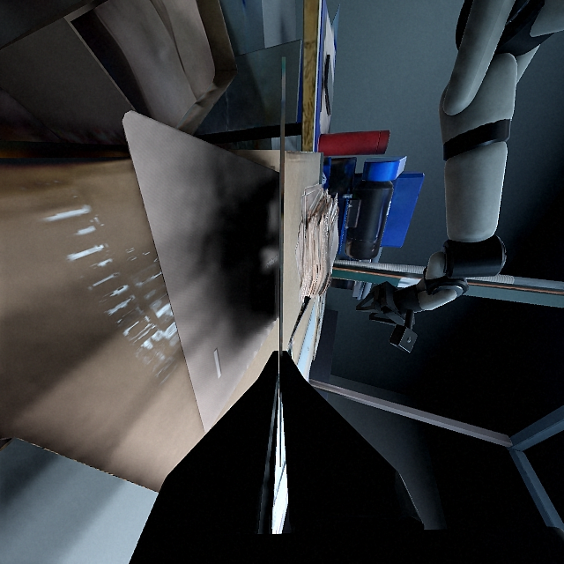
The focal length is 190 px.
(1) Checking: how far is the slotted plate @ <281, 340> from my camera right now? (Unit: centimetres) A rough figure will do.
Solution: About 9 cm.
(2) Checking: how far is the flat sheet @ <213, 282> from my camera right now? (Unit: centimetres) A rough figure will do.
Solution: About 14 cm.
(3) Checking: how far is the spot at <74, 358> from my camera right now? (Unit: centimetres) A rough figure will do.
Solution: About 7 cm.
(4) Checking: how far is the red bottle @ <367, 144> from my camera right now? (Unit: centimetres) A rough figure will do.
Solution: About 60 cm.
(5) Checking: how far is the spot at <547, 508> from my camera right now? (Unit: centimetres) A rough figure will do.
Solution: About 75 cm.
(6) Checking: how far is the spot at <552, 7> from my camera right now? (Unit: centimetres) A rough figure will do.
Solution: About 17 cm.
